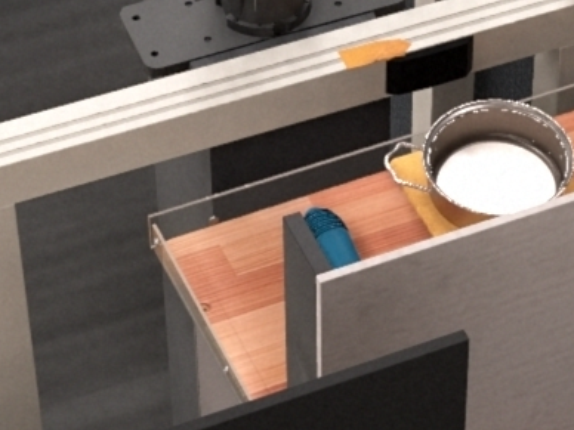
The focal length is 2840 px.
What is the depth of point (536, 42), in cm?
206.1
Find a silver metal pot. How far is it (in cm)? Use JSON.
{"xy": [539, 157], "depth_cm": 192.0}
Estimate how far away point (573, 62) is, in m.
2.092
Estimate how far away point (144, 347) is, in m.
2.798
